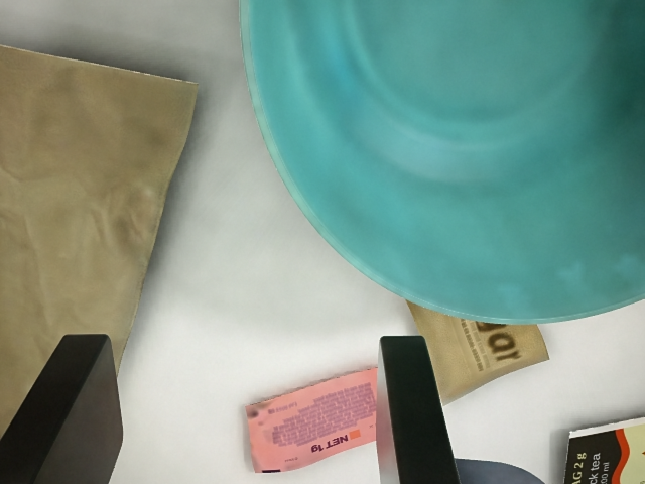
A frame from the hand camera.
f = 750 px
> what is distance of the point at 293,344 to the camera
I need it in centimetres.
Approximately 27.9 cm.
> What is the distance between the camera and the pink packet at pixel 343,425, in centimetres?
It's roughly 29.2 cm from the lens.
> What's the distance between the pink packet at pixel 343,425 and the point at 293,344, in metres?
0.040 m
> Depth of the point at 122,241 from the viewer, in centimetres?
Close to 24.1 cm.
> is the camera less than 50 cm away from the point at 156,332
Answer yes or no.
Yes.
